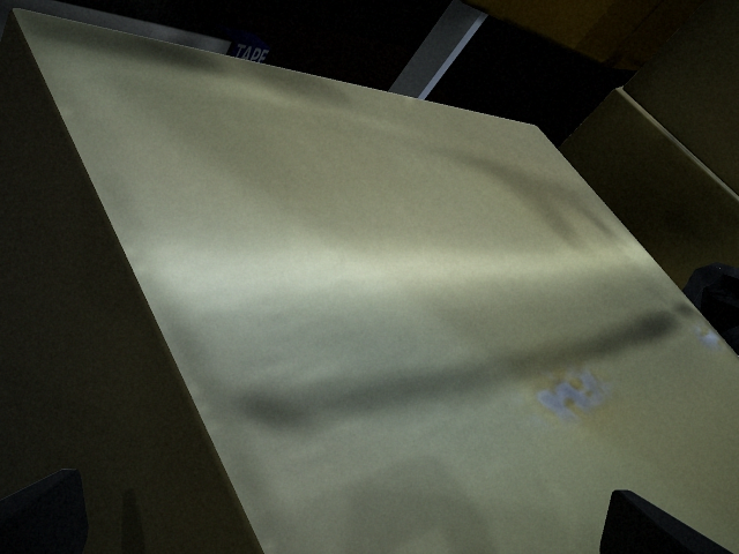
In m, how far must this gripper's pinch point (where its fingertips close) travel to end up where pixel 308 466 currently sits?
0.01

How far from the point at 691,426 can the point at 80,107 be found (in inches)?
7.86

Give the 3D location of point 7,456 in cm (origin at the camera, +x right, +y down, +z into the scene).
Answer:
(-9.5, 4.7, 17.5)

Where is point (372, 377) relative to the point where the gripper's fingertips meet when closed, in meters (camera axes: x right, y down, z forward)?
(0.005, -0.018, 0.028)

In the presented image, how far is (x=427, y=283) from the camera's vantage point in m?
0.18

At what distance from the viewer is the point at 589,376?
198 millimetres

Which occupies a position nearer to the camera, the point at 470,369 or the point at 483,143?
the point at 470,369

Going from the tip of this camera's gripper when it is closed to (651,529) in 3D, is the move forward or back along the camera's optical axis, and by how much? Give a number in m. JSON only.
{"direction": "back", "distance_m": 0.017}

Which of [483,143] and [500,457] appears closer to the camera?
[500,457]

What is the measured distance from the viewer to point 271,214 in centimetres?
16.1

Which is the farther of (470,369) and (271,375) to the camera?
(470,369)

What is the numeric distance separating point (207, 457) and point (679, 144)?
53.3 cm

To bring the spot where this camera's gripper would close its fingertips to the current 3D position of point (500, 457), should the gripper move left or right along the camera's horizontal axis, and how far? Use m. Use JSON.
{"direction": "right", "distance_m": 0.033}

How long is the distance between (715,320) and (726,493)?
0.20 metres

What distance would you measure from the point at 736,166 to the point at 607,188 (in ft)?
0.32

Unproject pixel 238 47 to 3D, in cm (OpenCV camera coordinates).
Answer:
(-10.1, -17.7, 51.3)

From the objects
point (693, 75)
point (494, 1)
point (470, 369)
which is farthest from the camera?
point (693, 75)

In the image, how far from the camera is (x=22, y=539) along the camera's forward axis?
9.3 cm

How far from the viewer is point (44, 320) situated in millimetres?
153

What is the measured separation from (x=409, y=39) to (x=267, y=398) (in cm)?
111.1

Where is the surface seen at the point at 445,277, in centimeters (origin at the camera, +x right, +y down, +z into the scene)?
(2.1, 0.0, 18.8)

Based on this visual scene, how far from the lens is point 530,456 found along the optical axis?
156 mm

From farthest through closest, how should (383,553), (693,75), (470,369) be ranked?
1. (693,75)
2. (470,369)
3. (383,553)

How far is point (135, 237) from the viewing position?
131 millimetres

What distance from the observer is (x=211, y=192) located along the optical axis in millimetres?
154

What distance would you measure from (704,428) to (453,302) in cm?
10.4

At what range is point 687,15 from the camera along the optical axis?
2.296 feet
